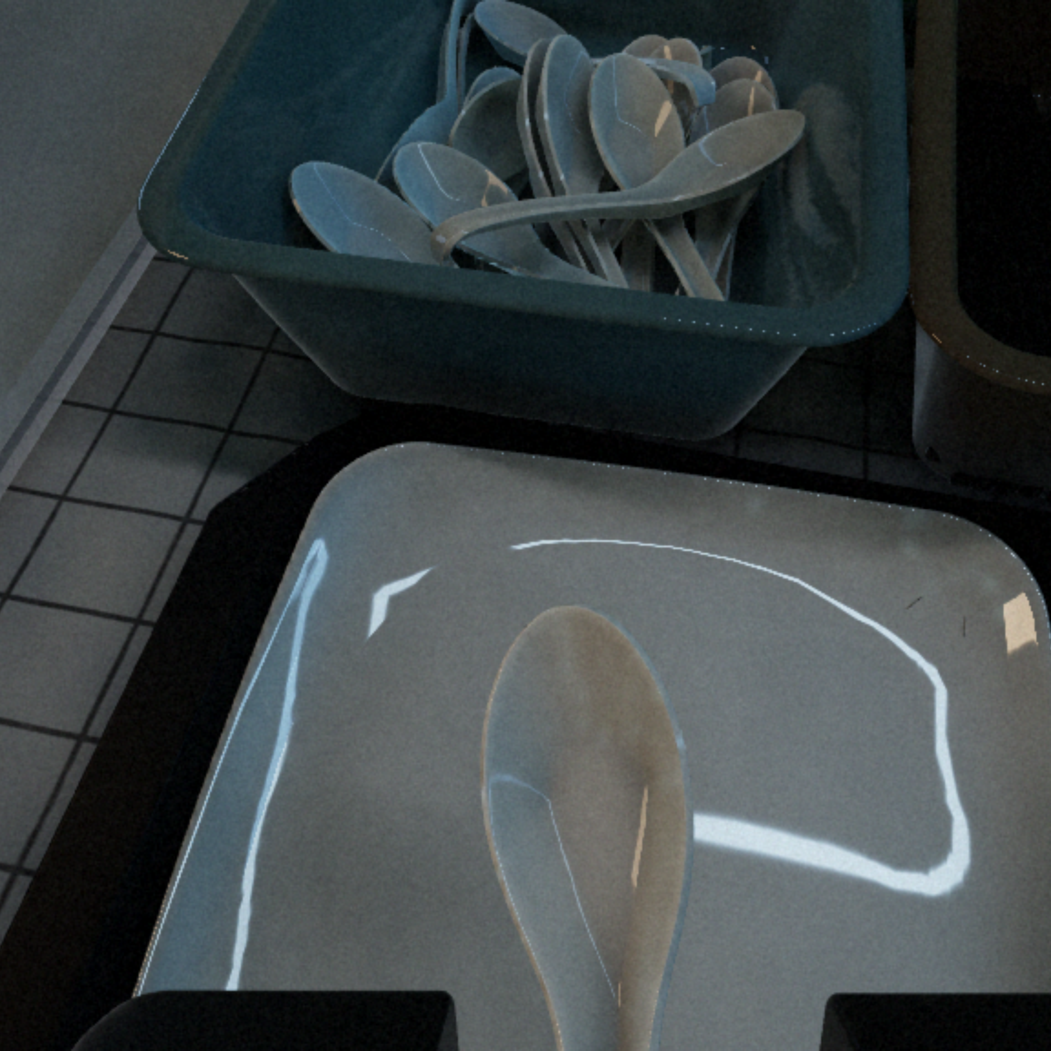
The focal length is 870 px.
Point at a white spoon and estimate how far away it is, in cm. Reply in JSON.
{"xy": [566, 730], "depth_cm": 16.9}
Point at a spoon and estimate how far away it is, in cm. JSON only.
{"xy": [621, 124], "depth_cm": 35.9}
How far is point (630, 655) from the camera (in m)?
0.159
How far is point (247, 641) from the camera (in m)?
0.259
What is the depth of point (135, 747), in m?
0.238
